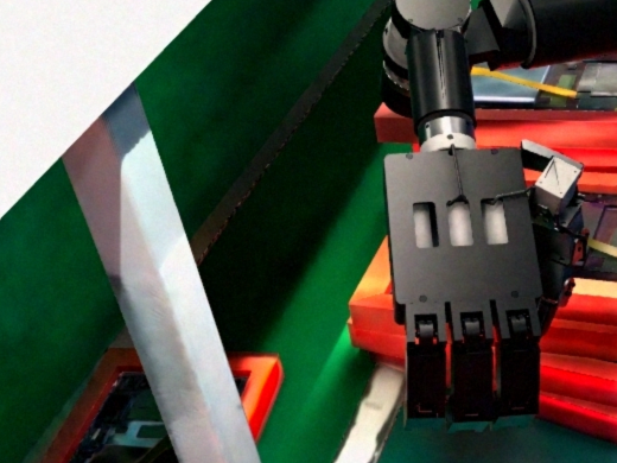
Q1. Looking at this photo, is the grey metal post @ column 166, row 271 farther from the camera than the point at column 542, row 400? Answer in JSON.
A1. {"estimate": false}

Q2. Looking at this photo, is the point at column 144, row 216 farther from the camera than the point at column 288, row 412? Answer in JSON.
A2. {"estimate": false}

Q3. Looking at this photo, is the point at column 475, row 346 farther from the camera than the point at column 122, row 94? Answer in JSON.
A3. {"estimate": true}

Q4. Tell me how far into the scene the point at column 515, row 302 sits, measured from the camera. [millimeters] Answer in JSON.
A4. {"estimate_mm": 797}

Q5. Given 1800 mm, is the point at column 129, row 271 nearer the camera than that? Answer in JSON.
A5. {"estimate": true}

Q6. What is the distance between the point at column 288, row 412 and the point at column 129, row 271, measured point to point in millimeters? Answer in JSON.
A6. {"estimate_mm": 520}

